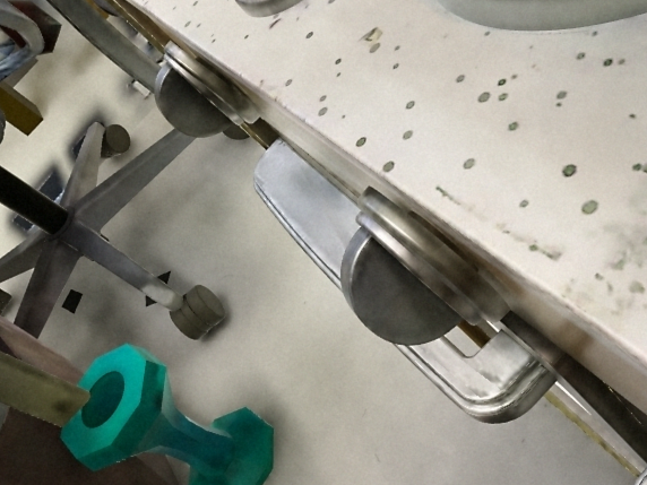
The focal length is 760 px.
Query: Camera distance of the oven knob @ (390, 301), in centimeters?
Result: Roughly 23cm.
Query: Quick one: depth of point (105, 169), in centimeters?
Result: About 163cm.
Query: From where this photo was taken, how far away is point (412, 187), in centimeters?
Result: It's 17cm away.
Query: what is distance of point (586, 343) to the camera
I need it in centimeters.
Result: Around 18cm.
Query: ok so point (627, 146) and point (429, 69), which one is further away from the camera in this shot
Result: Looks like point (429, 69).
